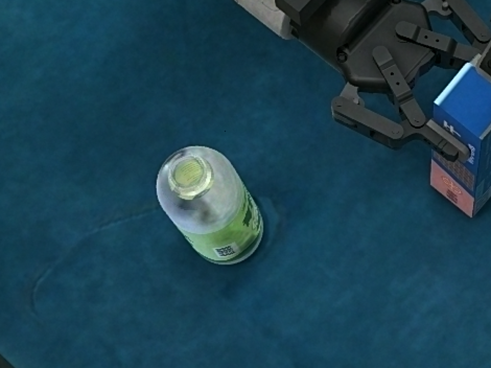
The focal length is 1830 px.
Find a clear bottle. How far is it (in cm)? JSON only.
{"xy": [205, 201], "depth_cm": 136.1}
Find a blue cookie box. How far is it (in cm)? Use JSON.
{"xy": [485, 171], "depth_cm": 141.2}
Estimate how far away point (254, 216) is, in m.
1.467
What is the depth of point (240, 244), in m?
1.466
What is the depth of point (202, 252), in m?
1.477
